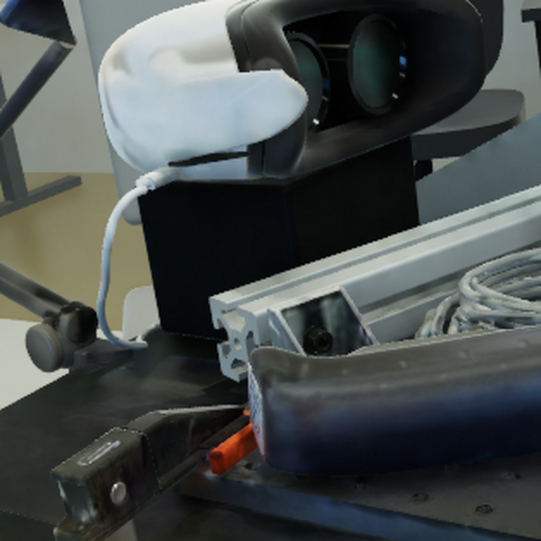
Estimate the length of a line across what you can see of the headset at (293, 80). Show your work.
True size ~ 20.4 cm
Edge pixels: (103, 112), (485, 49)
Size in the image = sqrt((485 - 103)**2 + (112 - 49)**2) = 387 px
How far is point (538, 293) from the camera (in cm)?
57.7
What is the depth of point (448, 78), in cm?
62.2
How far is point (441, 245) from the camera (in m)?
0.57
